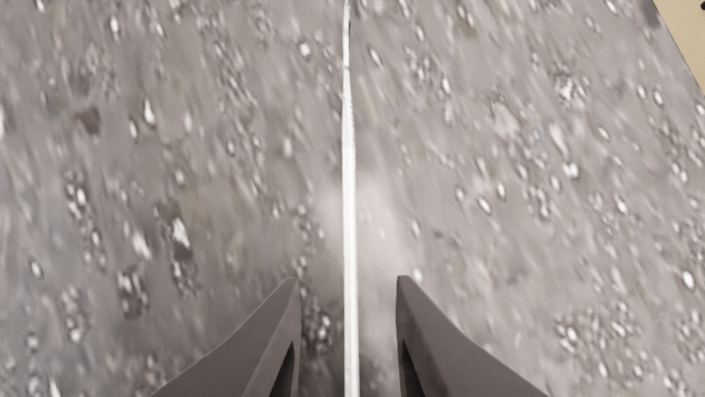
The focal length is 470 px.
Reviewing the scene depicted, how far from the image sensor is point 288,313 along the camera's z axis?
95 mm

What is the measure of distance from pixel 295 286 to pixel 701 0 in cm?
142.2

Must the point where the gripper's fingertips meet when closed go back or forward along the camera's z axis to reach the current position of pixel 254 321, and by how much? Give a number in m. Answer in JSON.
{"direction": "back", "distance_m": 0.030}

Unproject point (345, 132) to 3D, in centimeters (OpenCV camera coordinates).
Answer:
(-0.2, -2.0, 14.3)

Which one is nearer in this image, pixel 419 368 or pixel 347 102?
pixel 419 368

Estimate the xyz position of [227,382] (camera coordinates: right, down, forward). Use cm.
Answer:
(-1.7, 2.5, 6.5)

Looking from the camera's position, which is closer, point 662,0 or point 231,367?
point 231,367

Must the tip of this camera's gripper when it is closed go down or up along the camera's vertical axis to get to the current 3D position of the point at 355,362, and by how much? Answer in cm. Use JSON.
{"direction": "down", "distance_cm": 2.1}

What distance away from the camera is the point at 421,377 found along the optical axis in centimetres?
7.9

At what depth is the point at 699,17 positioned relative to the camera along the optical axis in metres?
1.123

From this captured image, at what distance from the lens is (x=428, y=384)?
7.4 centimetres

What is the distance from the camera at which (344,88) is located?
5.78 inches

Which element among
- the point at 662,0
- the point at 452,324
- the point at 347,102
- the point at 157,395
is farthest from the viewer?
the point at 662,0

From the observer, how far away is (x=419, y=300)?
0.094 meters

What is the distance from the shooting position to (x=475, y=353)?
0.072 m

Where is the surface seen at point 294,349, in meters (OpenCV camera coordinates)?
(-0.013, 0.033, 0.103)

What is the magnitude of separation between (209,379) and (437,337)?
36mm

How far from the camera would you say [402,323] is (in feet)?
0.328

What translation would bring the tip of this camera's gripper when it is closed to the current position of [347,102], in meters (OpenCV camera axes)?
(0.000, -0.053, 0.030)

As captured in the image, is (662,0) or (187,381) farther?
(662,0)

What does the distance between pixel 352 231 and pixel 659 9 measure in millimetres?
1316

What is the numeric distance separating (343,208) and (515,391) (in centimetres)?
8.5

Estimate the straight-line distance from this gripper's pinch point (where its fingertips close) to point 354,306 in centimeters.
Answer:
1.9

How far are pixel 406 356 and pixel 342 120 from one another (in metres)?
0.073

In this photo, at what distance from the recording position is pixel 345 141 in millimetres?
143

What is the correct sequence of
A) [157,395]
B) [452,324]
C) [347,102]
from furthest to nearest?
[347,102] > [452,324] > [157,395]
